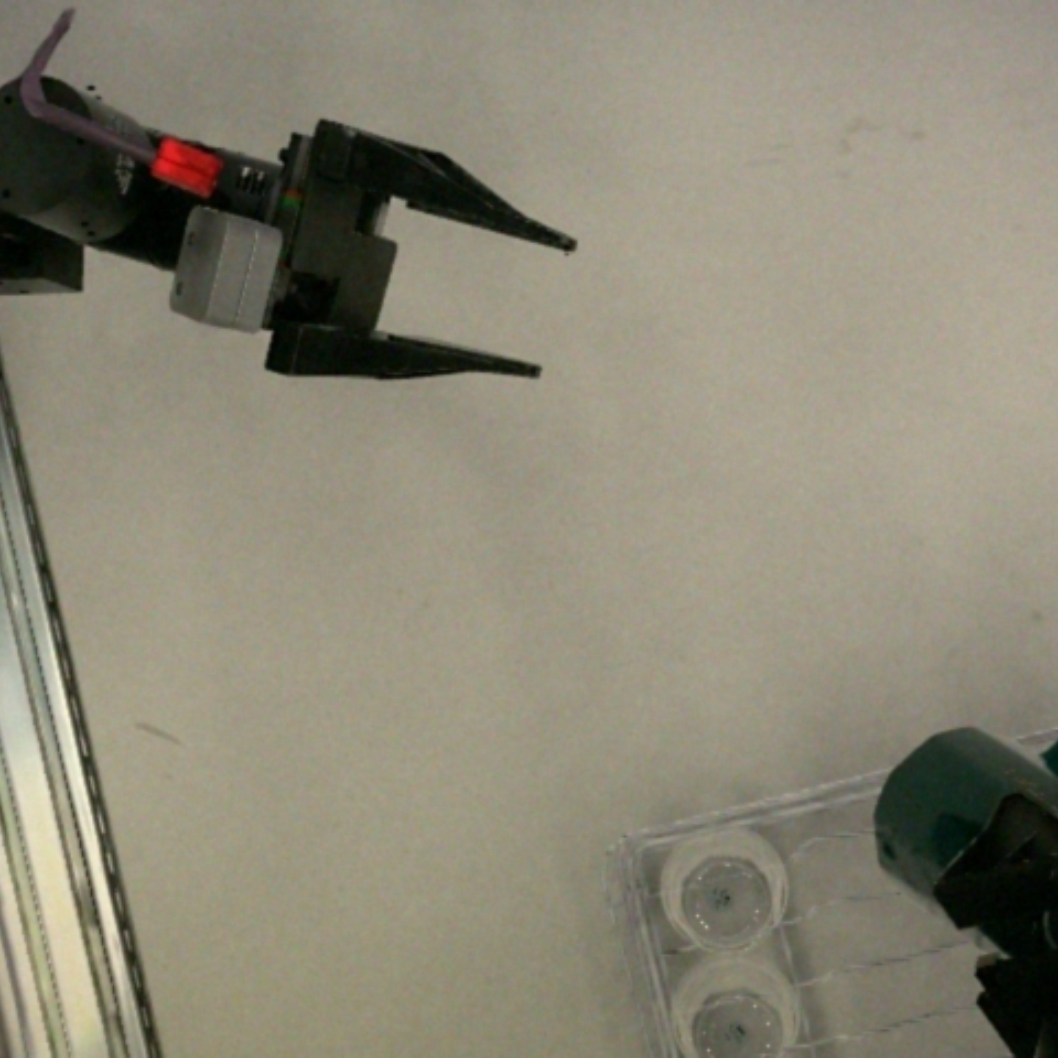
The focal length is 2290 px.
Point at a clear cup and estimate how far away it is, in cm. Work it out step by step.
Pixel: (726, 878)
Opposite edges: (663, 906), (786, 879)
Span in the image = √((786 − 663)² + (906 − 879)²) = 126 px
Real span ≈ 6.1 cm
Depth = focal length × real span / span in the image = 2290 × 6.1 / 126 = 110.9 cm
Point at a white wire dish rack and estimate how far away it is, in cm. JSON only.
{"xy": [803, 812], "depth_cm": 112.4}
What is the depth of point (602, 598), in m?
1.191
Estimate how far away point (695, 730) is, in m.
1.183
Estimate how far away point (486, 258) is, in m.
1.207
